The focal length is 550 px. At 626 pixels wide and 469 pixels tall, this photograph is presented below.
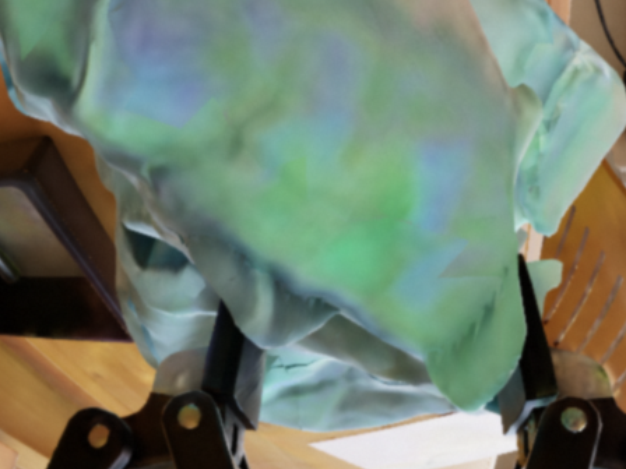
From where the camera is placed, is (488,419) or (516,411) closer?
(516,411)

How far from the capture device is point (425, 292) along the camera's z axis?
10.9 centimetres

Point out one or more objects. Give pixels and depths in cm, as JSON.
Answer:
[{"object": "tray", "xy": [51, 214], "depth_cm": 28.4}, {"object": "white paper sheet", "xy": [447, 438], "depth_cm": 66.5}, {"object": "blue cloth", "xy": [196, 25], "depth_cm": 9.0}]

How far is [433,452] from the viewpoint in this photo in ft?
2.341

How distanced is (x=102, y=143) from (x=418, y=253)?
0.064 meters

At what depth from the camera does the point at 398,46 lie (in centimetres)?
11.1

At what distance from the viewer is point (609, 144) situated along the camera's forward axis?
199 mm

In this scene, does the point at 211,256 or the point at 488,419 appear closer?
the point at 211,256

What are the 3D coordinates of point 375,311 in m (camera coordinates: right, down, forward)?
(0.013, 0.017, 0.114)

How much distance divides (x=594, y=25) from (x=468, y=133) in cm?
111.5

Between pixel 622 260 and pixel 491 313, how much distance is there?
1.675ft

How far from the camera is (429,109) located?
0.363 feet

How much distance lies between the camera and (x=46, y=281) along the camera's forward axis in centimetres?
42.6

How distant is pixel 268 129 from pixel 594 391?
0.269 ft

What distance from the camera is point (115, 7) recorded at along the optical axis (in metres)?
0.084

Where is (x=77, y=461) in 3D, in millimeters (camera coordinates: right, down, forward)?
(-45, 43, 91)

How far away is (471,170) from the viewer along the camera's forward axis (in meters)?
0.110

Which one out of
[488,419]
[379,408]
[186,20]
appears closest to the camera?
[186,20]
